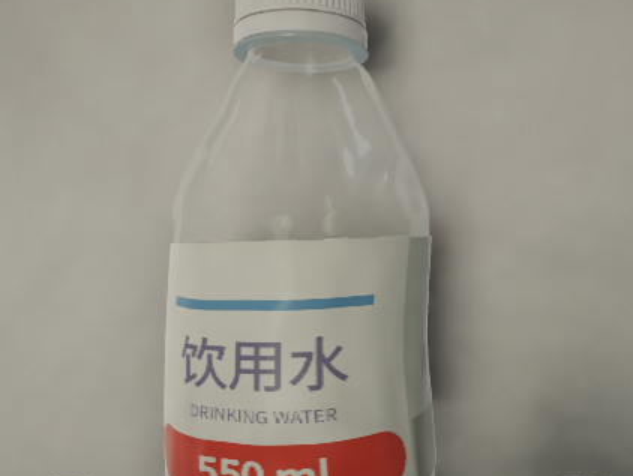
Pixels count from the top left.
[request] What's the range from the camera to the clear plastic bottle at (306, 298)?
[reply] Estimated at 10.5 centimeters.
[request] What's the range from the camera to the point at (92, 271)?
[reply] Estimated at 17.6 centimeters.
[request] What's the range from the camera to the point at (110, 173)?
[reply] Estimated at 17.3 centimeters.
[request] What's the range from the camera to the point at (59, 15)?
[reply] Estimated at 17.1 centimeters.
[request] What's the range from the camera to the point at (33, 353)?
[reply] Estimated at 17.9 centimeters.
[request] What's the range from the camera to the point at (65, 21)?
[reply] Estimated at 17.1 centimeters.
